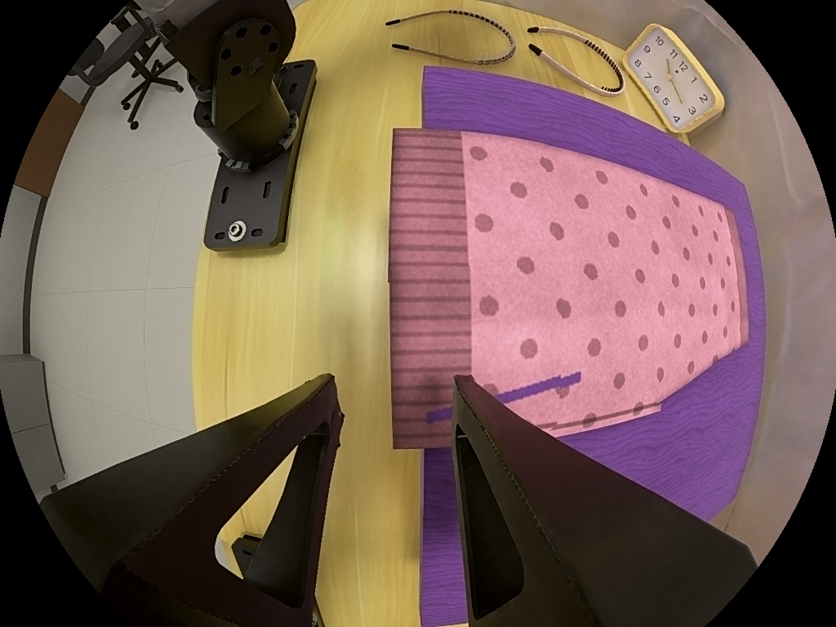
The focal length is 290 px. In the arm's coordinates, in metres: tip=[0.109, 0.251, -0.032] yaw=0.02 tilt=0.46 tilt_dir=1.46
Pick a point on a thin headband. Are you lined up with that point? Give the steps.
Thin headband: at (416, 50)
Where the gripper would land: (395, 374)
Gap right in the picture ≈ 0.015 m
Gap up in the picture ≈ 0.313 m
Picture right, in the arm's axes = (cos(yaw), sin(yaw)) = (cos(0.02), sin(0.02)) = (1.000, 0.020)
Picture up, in the arm's axes = (-sin(yaw), cos(yaw)) = (-0.020, 1.000)
Move = gap right · picture right + gap up · picture up = 0.015 · (1.000, 0.020) + 0.313 · (-0.020, 1.000) = (0.009, 0.313) m
Target = tip + move = (0.109, 0.251) + (0.009, 0.313) = (0.118, 0.564) m
Distance to move = √(0.009² + 0.313²) = 0.313 m
Lined up (within 0.02 m)? 0.313 ≥ 0.02, so no
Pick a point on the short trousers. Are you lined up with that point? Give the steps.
Short trousers: at (597, 268)
Where the gripper would land: (395, 374)
Gap right in the picture ≈ 0.095 m
Gap up in the picture ≈ 0.046 m
Picture right, in the arm's axes = (cos(yaw), sin(yaw)) = (cos(0.02), sin(0.02)) = (1.000, 0.020)
Picture up, in the arm's axes = (-sin(yaw), cos(yaw)) = (-0.020, 1.000)
Move = gap right · picture right + gap up · picture up = 0.095 · (1.000, 0.020) + 0.046 · (-0.020, 1.000) = (0.094, 0.048) m
Target = tip + move = (0.109, 0.251) + (0.094, 0.048) = (0.203, 0.299) m
Distance to move = √(0.094² + 0.048²) = 0.106 m
Lined up (within 0.02 m)? 0.106 ≥ 0.02, so no
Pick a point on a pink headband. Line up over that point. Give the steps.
Pink headband: at (555, 64)
Where the gripper would land: (395, 374)
Gap right in the picture ≈ 0.183 m
Gap up in the picture ≈ 0.328 m
Picture right, in the arm's axes = (cos(yaw), sin(yaw)) = (cos(0.02), sin(0.02)) = (1.000, 0.020)
Picture up, in the arm's axes = (-sin(yaw), cos(yaw)) = (-0.020, 1.000)
Move = gap right · picture right + gap up · picture up = 0.183 · (1.000, 0.020) + 0.328 · (-0.020, 1.000) = (0.176, 0.332) m
Target = tip + move = (0.109, 0.251) + (0.176, 0.332) = (0.285, 0.583) m
Distance to move = √(0.176² + 0.332²) = 0.376 m
Lined up already (within 0.02 m)? 0.376 ≥ 0.02, so no
